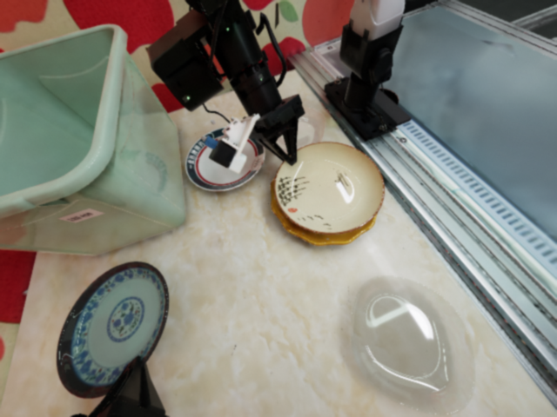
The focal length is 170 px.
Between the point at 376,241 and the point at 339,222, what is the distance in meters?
0.076

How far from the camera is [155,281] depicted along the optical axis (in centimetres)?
25.4

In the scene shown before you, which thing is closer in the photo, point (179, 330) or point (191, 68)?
point (191, 68)

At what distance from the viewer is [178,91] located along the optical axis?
0.216 metres

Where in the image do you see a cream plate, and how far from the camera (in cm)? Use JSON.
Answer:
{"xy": [314, 192], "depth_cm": 30.9}

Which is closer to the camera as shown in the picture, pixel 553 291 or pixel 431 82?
pixel 553 291

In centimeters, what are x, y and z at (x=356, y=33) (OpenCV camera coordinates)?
(12.4, -27.9, 27.4)

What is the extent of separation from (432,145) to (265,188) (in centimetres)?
35.4

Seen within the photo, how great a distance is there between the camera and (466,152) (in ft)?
1.112

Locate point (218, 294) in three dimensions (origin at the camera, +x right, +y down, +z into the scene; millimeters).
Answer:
(-100, 143, 285)

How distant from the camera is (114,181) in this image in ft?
0.655

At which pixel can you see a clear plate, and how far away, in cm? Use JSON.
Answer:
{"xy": [421, 341], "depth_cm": 23.2}

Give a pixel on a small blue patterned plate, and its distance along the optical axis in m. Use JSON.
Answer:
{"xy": [92, 356], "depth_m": 0.224}

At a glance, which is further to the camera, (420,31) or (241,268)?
(420,31)

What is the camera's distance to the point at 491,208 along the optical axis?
292mm

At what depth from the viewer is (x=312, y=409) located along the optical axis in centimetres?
21.9

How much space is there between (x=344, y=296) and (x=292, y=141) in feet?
0.868

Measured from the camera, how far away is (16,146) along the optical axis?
0.963 ft

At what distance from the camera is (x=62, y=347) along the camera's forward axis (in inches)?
8.76

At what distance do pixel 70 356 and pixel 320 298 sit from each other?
0.339 m
